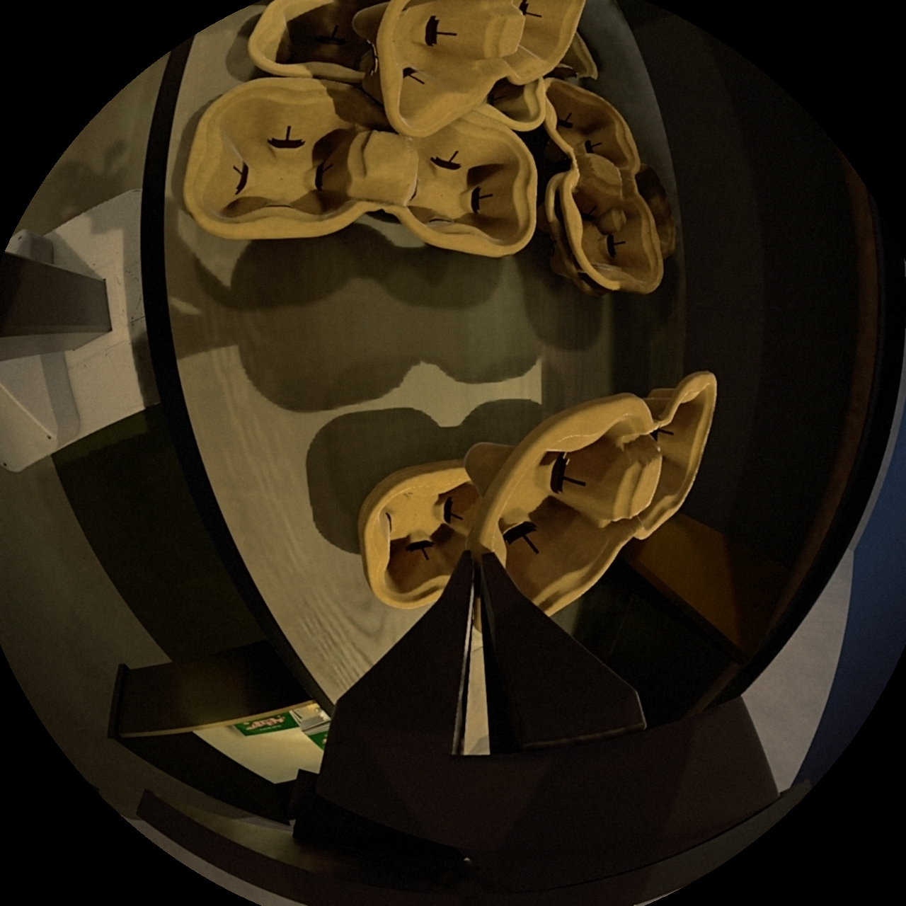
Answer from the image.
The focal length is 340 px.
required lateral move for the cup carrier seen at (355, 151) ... left
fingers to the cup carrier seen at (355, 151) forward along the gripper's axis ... 4.0in
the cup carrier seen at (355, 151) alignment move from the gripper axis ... left: 2.6in / up: 6.9in
